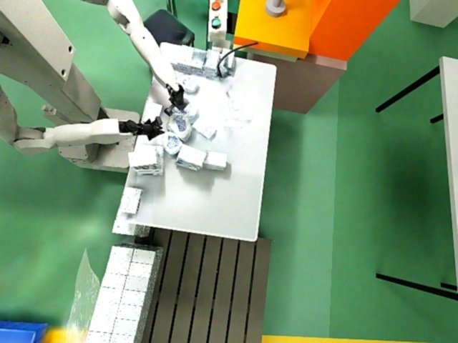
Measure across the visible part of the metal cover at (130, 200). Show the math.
True span ≈ 13.5 cm
Opposite edges: (128, 212), (133, 188)
Span in pixels = √((133 − 128)² + (212 − 188)²) = 25 px
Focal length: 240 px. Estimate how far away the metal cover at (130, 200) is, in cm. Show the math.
Distance from the camera = focal length × true span ÷ span in pixels = 240 × 13.5 ÷ 25 = 129.6 cm
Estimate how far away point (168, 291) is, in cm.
185.1
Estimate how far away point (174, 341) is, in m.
1.779
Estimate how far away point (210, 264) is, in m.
1.930
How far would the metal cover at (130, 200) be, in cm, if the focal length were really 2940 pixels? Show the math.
Distance from the camera = focal length × true span ÷ span in pixels = 2940 × 13.5 ÷ 25 = 1587.6 cm
